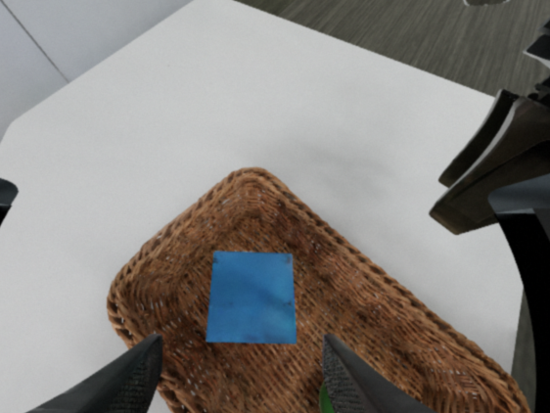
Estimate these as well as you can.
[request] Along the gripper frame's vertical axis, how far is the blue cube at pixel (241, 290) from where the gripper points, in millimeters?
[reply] up by 22
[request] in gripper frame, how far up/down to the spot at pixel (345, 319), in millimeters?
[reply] down by 48
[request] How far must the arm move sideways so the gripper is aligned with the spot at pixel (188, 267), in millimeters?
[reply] left by 63
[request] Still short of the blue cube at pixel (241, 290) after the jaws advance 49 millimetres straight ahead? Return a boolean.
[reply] false
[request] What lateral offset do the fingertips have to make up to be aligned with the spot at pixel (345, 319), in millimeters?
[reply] right by 98
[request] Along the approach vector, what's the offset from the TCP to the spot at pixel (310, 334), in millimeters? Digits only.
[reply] 93
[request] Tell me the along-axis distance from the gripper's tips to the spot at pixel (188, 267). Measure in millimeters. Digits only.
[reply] 123
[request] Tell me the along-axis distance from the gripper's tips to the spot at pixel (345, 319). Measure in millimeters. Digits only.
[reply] 104
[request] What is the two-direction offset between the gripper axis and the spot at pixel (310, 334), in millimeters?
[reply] right by 61 / down by 57
